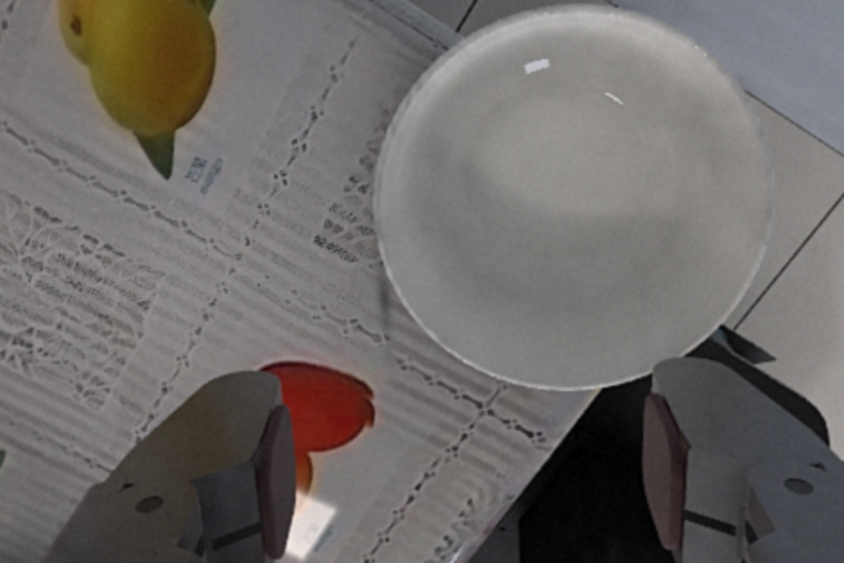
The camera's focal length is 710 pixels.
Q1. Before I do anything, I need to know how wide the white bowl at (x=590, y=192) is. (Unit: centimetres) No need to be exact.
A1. 13 centimetres

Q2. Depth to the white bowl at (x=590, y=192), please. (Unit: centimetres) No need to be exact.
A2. 28 centimetres

